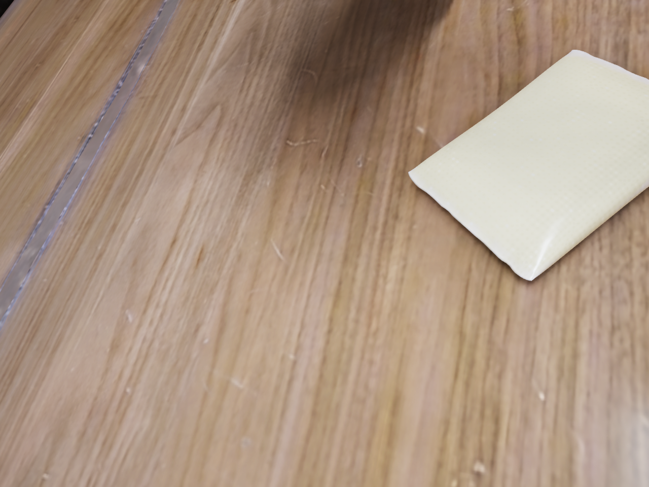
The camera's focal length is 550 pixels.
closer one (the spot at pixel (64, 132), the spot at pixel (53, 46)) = The spot at pixel (64, 132)
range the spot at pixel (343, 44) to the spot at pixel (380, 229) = 14.9 cm
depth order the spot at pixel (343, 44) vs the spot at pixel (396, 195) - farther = The spot at pixel (343, 44)
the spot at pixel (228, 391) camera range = 24.6 cm
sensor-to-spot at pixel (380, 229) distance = 26.2 cm
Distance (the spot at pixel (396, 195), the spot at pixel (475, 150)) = 4.3 cm
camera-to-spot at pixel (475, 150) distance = 24.6 cm
